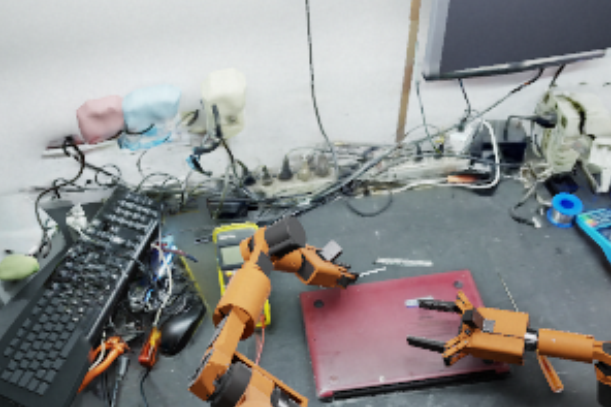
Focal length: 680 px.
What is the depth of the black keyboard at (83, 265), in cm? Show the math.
Physical size ≈ 46.7 cm
Edges: (14, 403), (123, 188)
Size in pixels = √((123 − 14)² + (403 − 188)²) = 241 px
Distance = focal length × physical size ÷ size in pixels = 680 × 46.7 ÷ 241 = 131.8 cm
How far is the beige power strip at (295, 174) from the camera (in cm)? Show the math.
Physical size ≈ 20.9 cm
Edges: (243, 182), (334, 169)
Size in pixels = √((334 − 243)² + (182 − 169)²) = 92 px
Distance = focal length × physical size ÷ size in pixels = 680 × 20.9 ÷ 92 = 154.5 cm
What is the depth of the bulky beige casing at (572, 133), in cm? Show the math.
Physical size ≈ 16.5 cm
Edges: (541, 150), (610, 113)
Size in pixels = √((610 − 541)² + (150 − 113)²) = 78 px
Distance = focal length × physical size ÷ size in pixels = 680 × 16.5 ÷ 78 = 143.8 cm
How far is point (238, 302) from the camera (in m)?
0.912
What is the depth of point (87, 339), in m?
1.264
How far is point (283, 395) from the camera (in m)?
0.827
